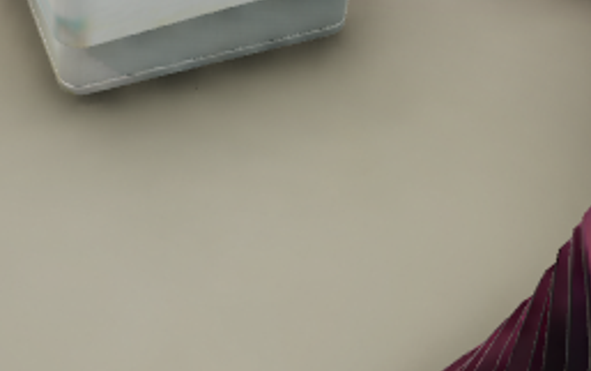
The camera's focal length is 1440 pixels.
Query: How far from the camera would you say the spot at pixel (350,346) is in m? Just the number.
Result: 0.262
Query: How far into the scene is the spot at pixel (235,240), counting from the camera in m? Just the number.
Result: 0.278
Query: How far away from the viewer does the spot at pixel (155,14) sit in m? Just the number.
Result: 0.284
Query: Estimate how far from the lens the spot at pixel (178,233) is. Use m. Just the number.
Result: 0.278
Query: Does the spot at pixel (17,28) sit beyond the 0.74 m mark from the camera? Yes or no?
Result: no
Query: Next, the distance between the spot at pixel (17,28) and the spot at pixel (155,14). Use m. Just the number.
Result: 0.046
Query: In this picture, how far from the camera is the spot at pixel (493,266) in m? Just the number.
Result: 0.277
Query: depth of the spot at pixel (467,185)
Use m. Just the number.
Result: 0.291
